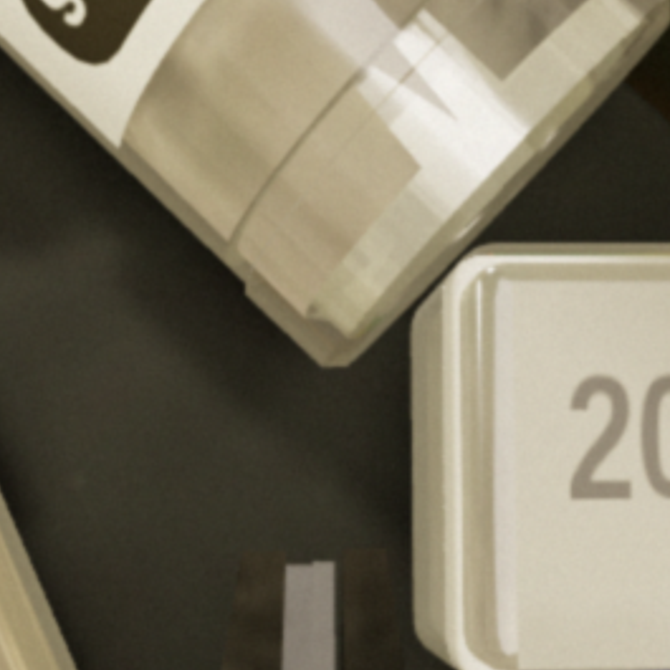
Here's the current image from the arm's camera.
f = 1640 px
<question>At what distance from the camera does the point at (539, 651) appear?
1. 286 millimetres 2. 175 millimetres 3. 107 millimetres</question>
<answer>2.</answer>
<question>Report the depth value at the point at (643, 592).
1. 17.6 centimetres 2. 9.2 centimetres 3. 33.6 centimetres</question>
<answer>1.</answer>
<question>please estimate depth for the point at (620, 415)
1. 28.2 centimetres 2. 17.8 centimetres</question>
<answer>2.</answer>
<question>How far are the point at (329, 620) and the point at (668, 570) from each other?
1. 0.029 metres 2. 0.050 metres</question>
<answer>2.</answer>
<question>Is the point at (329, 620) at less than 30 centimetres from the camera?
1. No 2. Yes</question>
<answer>2.</answer>
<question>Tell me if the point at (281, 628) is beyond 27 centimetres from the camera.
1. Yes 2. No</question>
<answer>2.</answer>
